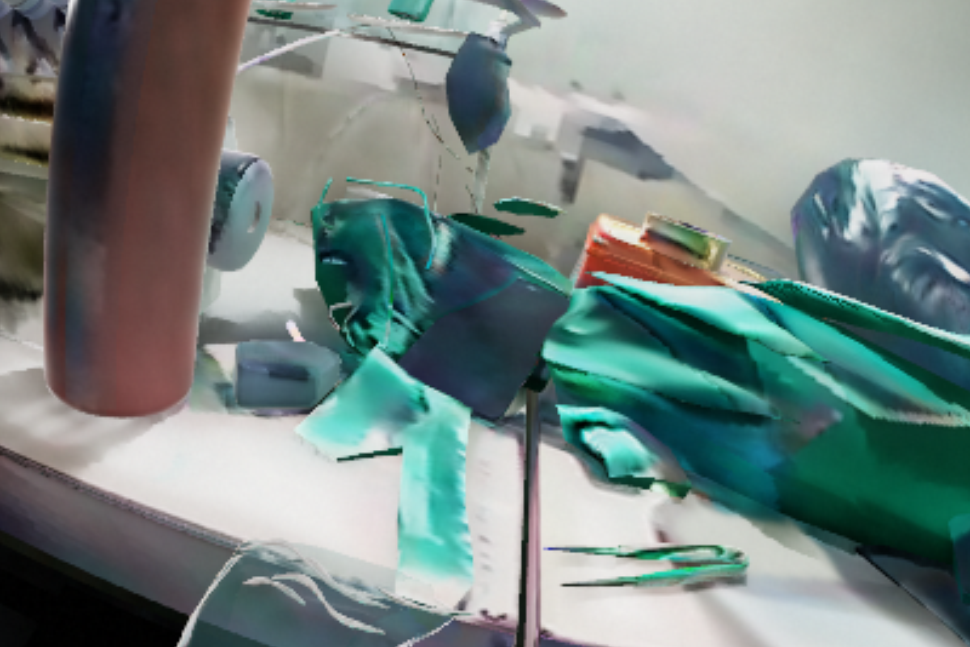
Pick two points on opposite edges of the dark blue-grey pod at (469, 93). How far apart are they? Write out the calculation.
Real span ≈ 5.9 cm
Opposite edges: (446, 93), (509, 93)
Apparent span = 509 − 446 = 63 px
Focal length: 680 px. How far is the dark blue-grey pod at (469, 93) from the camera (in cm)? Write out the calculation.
Distance from the camera = focal length × real span ÷ apparent span = 680 × 5.9 ÷ 63 = 63.7 cm
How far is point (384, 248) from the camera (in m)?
0.478
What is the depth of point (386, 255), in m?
0.476
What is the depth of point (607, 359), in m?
0.417
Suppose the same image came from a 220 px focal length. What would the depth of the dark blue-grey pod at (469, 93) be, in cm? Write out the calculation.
Distance from the camera = focal length × real span ÷ apparent span = 220 × 5.9 ÷ 63 = 20.6 cm
